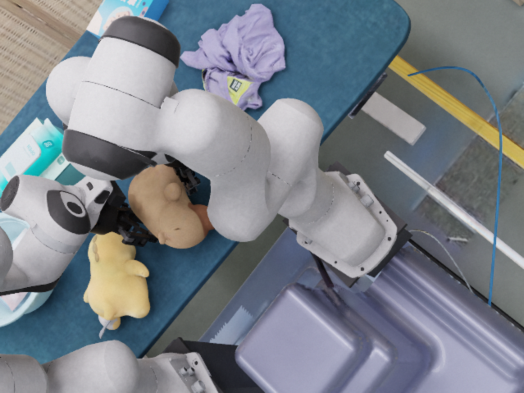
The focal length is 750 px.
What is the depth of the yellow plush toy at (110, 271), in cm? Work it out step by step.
Actual size ~ 18.9 cm
Opposite edges: (94, 235), (129, 315)
Size in pixels = sqrt((129 - 94)**2 + (315 - 235)**2) = 87 px
Distance from the camera = focal length * actual size / size in pixels = 750 * 18.9 / 87 = 162.9 cm
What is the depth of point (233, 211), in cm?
116.9
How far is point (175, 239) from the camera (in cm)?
152.7
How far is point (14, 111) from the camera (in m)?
2.621
